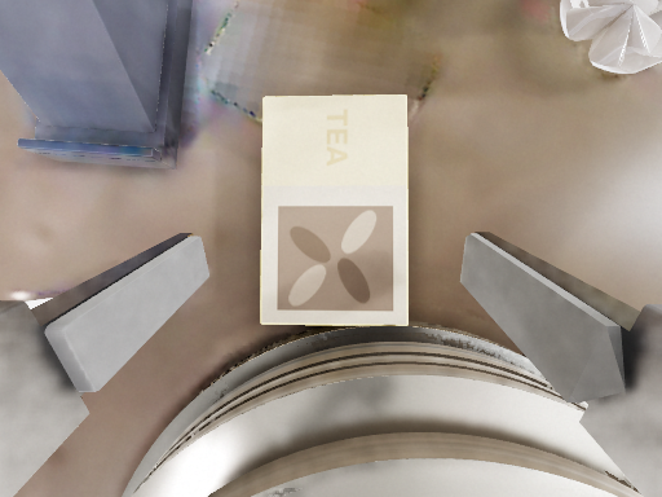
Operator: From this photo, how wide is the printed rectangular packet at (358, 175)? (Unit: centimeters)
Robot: 5.6 centimeters
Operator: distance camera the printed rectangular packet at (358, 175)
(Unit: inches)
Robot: 3.8 inches
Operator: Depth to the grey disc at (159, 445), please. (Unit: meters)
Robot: 0.106 meters
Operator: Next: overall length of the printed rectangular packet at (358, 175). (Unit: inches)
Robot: 3.5 inches
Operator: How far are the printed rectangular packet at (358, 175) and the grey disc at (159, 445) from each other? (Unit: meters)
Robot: 0.139 meters
